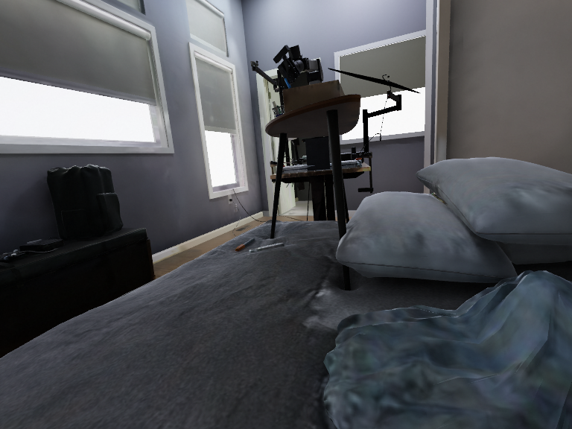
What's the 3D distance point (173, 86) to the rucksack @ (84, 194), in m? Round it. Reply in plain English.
Approximately 1.6 meters.
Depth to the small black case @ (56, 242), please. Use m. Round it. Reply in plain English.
It's 1.5 meters away.
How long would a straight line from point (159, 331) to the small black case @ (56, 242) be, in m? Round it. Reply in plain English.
Somewhere around 1.4 meters.
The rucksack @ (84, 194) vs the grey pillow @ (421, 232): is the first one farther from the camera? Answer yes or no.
yes
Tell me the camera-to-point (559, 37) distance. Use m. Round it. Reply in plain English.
It's roughly 1.8 meters from the lens.
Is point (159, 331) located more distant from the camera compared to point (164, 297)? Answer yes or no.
no
